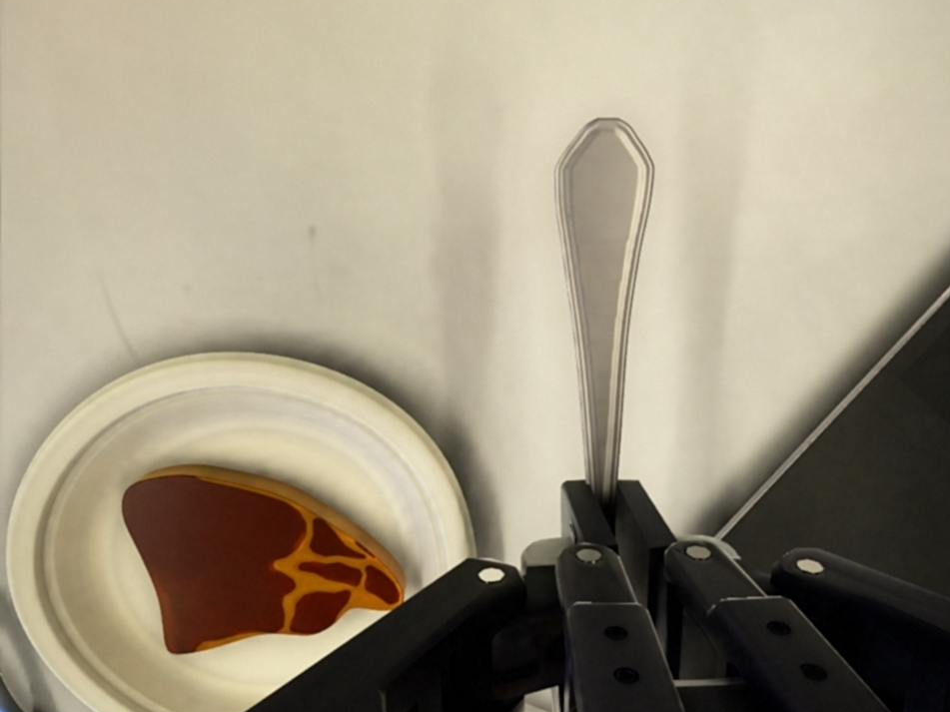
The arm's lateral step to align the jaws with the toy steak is 9.9 centimetres to the left.
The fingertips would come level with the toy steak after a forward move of 5.0 centimetres.
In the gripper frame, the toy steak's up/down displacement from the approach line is 3.9 centimetres down.
